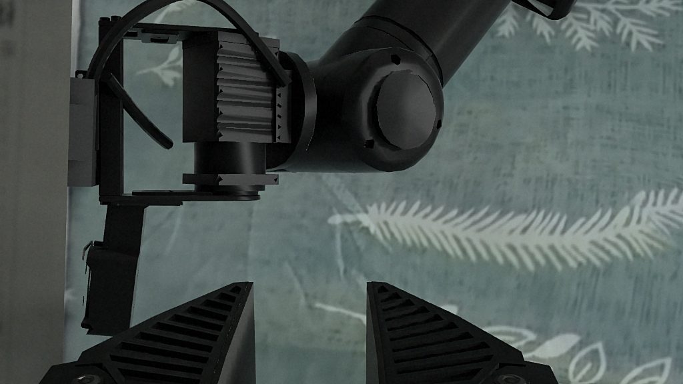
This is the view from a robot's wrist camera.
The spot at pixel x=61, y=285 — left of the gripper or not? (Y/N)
Y

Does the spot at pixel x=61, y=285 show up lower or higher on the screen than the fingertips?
higher

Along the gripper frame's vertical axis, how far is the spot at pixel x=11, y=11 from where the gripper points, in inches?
up: 2.9 inches

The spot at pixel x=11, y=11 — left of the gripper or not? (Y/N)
Y

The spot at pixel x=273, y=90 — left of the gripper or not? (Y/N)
Y

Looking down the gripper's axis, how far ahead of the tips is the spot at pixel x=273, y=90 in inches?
11.0 inches

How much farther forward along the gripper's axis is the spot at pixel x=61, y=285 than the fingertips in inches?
0.6 inches

